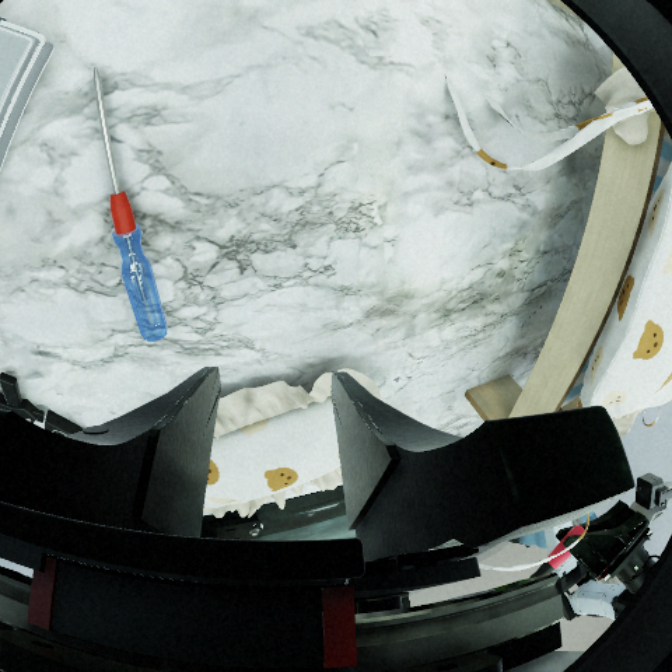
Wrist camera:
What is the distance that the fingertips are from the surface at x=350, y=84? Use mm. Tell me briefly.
197 mm.

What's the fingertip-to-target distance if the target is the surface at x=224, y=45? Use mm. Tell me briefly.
193 mm away.

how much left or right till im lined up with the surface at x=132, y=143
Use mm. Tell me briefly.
About 89 mm to the left, I think.

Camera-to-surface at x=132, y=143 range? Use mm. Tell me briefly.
Close to 191 mm.

